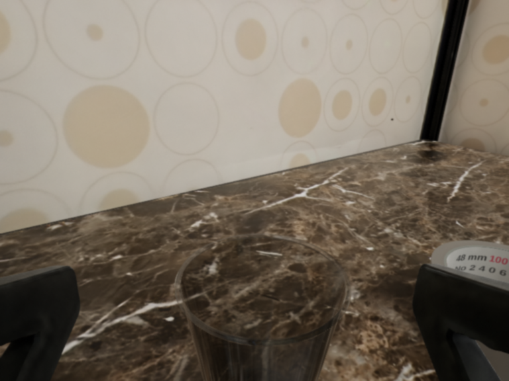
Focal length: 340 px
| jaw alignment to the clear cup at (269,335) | right 0.011 m, down 0.094 m |
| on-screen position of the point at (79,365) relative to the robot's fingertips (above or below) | below |
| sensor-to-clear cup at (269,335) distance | 0.202 m |
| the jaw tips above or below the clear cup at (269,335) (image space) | above |
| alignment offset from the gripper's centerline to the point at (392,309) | right 0.109 m, down 0.116 m |
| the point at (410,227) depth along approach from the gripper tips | 0.279 m |
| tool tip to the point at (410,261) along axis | 0.210 m |
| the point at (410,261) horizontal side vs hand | right |
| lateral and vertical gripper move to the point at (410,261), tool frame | right 0.152 m, down 0.113 m |
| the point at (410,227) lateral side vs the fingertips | right |
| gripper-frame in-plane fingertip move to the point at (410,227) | right 0.182 m, down 0.109 m |
